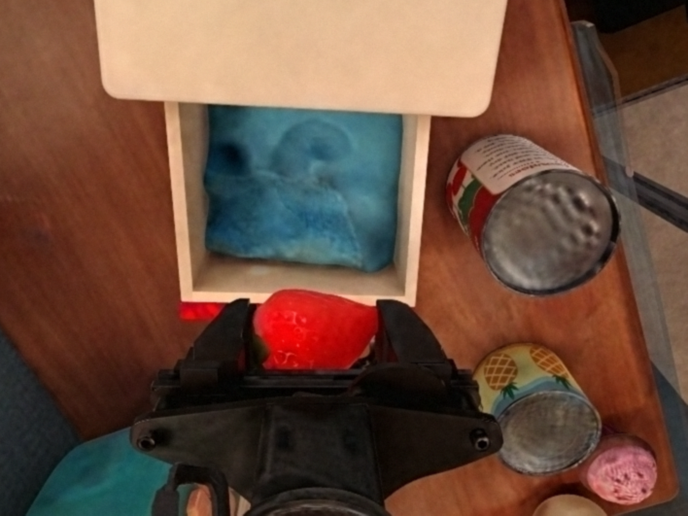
> If I wanted my jaws lined up with the pink cupcake @ 609,472, how far would I slide sideways?
a) right by 7.4 inches b) left by 7.4 inches
a) right by 7.4 inches
> Still short of the pink cupcake @ 609,472 after the jaws advance 1.7 inches straight ahead?
a) No b) Yes
b) Yes
> Along the gripper's own up/down axis, how far is the pink cupcake @ 609,472 from the gripper's pointing line?
a) up by 6.1 inches b) down by 6.1 inches
b) down by 6.1 inches
